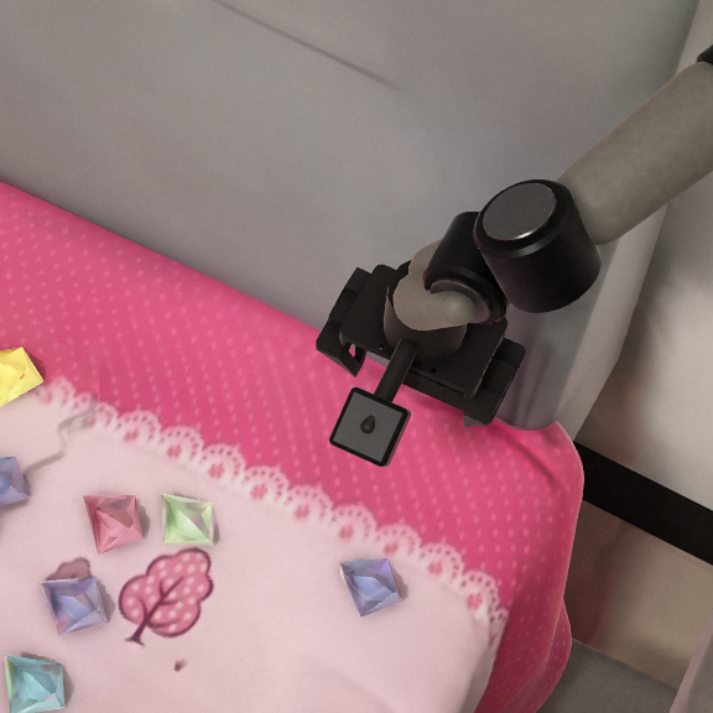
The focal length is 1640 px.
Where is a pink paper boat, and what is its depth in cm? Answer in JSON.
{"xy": [113, 520], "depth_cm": 128.0}
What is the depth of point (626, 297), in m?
1.431
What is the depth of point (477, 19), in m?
1.085
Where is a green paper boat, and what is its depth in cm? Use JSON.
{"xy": [196, 524], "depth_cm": 128.6}
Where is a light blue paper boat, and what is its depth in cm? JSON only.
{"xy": [25, 693], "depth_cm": 124.4}
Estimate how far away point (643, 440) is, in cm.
173.1
